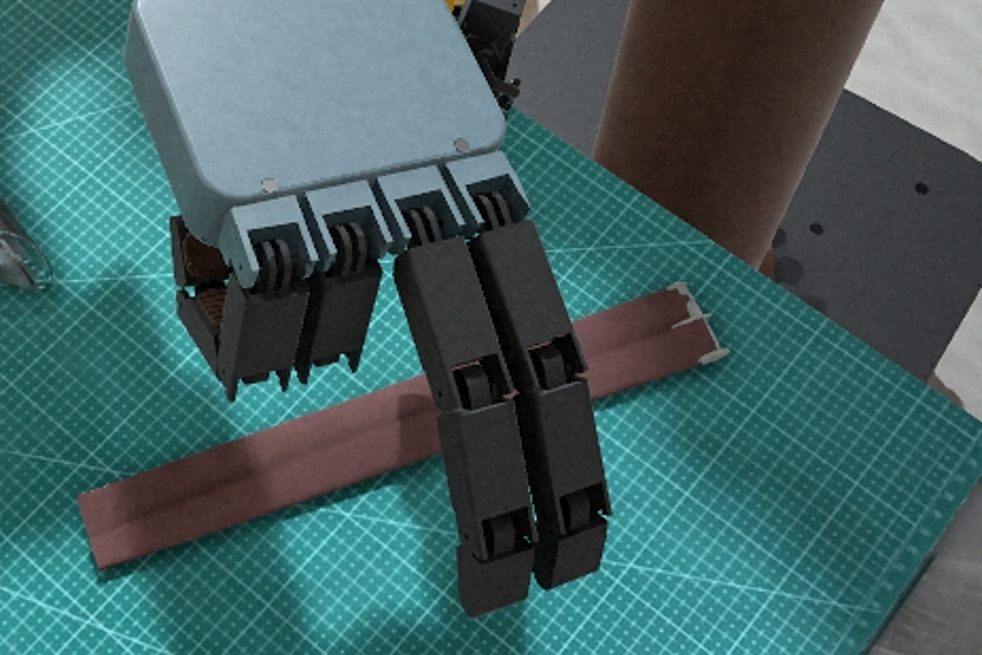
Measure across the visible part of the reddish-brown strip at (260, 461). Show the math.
Real size ≈ 3.4 cm
Endpoints: (251, 434), (277, 510)
Size in the image = √((277 - 251)² + (510 - 434)²) = 80 px
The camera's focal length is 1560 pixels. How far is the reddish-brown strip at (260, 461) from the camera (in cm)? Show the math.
Distance = focal length · real size / size in the image = 1560 · 3.4 / 80 = 66.3 cm
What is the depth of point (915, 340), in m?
1.304
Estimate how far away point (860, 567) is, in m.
0.621
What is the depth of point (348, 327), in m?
0.502
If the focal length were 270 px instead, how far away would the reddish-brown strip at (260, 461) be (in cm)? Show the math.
Distance = focal length · real size / size in the image = 270 · 3.4 / 80 = 11.5 cm
